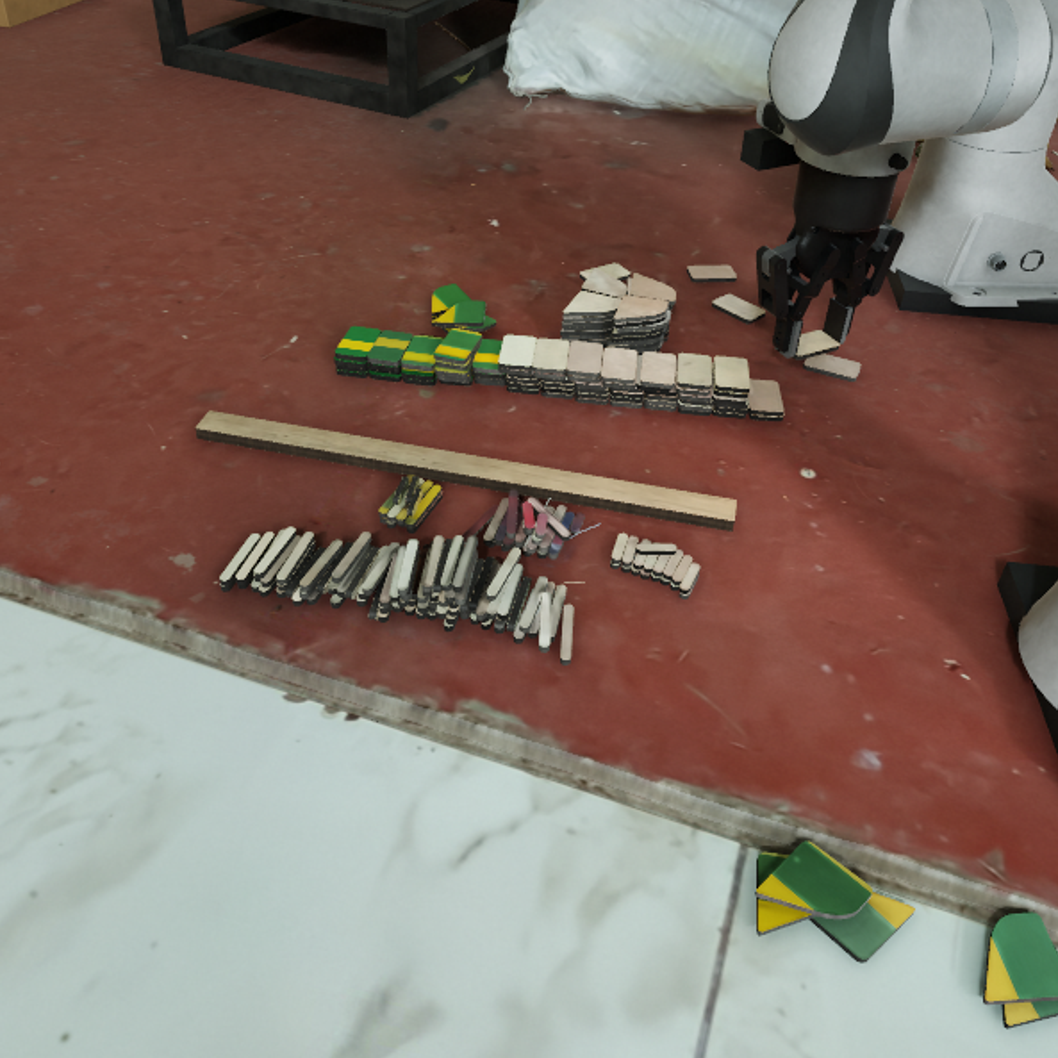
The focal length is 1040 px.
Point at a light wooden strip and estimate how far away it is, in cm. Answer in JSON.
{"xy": [718, 507], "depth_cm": 76.1}
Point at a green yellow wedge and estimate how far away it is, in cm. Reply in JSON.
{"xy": [832, 885], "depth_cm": 53.3}
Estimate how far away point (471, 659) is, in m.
0.649
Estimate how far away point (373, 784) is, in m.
0.585
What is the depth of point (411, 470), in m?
0.787
